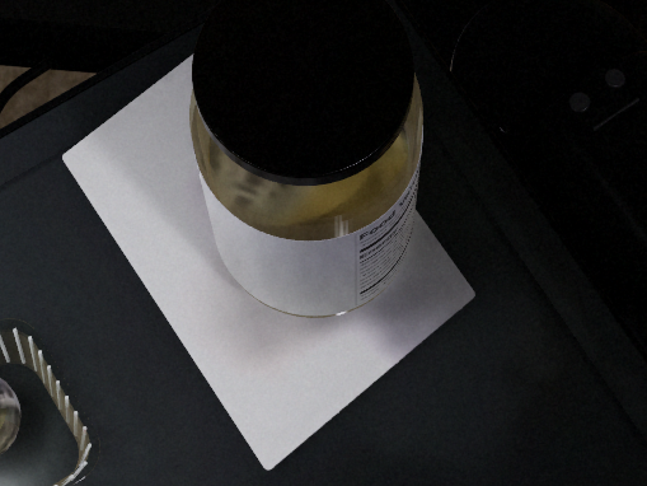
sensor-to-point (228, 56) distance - 24.1 inches
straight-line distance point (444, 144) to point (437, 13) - 14.9 inches
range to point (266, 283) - 28.0 inches
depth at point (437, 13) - 45.6 inches
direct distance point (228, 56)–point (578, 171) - 11.9 inches
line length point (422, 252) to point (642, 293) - 5.4 inches
